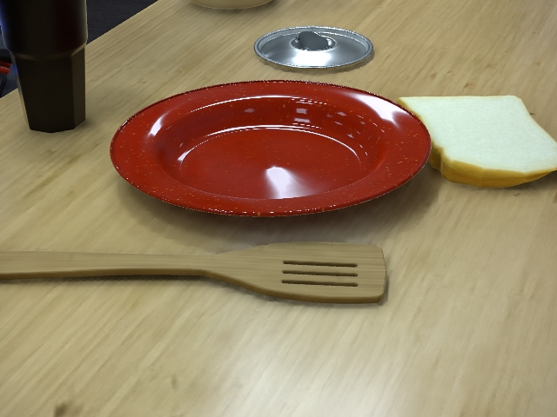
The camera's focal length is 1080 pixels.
Estimate how far from the lens the wooden utensil @ column 287, row 280 is.
1) 2831 mm
2) 1421 mm
3) 713 mm
3) 713 mm
Find the depth of the red plate @ column 241, row 161.
1) 1280 mm
2) 879 mm
2) 879 mm
Work out how far the silver pot lid @ column 282, row 42 is from the camera's viewpoint.
1) 2512 mm
2) 3785 mm
3) 1668 mm
4) 1107 mm
4) 1107 mm
How far is pixel column 37, row 76 from where the picture was taken?
1) 1914 mm
2) 904 mm
3) 427 mm
4) 4051 mm
2) 904 mm
What is the distance between the camera and pixel column 7, row 221?
1) 799 mm
2) 539 mm
3) 363 mm
1) 799 mm
